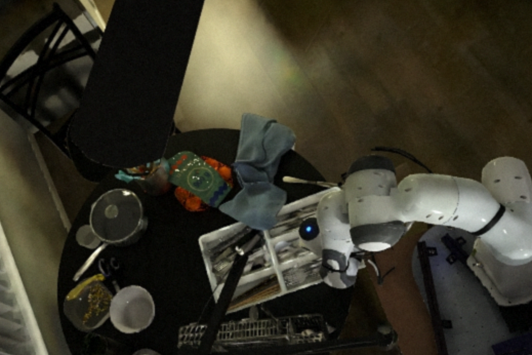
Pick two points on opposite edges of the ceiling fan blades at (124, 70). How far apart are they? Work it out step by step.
Real span ≈ 14.4 cm
Endpoints: (93, 62), (181, 86)
Span in pixels = sqrt((181 - 93)^2 + (86 - 62)^2) = 91 px
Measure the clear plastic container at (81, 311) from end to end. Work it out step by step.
Real span ≈ 16.9 cm
Endpoints: (71, 322), (106, 287)
Span in pixels = sqrt((106 - 71)^2 + (322 - 287)^2) = 49 px
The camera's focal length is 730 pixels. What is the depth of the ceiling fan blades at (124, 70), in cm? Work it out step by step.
Depth = focal length * real span / span in pixels = 730 * 14.4 / 91 = 115.5 cm
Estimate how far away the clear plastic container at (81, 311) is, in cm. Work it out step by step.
Depth = focal length * real span / span in pixels = 730 * 16.9 / 49 = 251.8 cm
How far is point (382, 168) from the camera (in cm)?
160.8
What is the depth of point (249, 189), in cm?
244.0
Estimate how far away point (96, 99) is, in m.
1.098
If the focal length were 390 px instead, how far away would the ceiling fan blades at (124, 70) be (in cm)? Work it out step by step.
Depth = focal length * real span / span in pixels = 390 * 14.4 / 91 = 61.7 cm
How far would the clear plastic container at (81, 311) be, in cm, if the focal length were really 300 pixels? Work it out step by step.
Depth = focal length * real span / span in pixels = 300 * 16.9 / 49 = 103.5 cm
